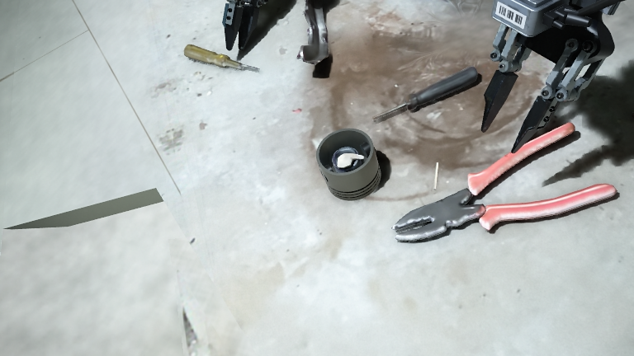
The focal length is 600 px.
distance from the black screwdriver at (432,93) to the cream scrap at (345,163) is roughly 14.1 centimeters
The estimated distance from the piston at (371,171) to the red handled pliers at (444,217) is 8.9 centimeters.
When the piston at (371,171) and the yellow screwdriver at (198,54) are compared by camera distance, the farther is the yellow screwdriver.
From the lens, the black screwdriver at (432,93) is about 68.4 centimeters away.
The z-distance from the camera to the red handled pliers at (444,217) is 59.3 centimeters.
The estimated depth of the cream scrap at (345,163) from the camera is 63.1 centimeters.
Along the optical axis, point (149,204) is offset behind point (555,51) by 26.3 centimeters.
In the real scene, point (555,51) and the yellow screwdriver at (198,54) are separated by 49.7 centimeters, point to point.
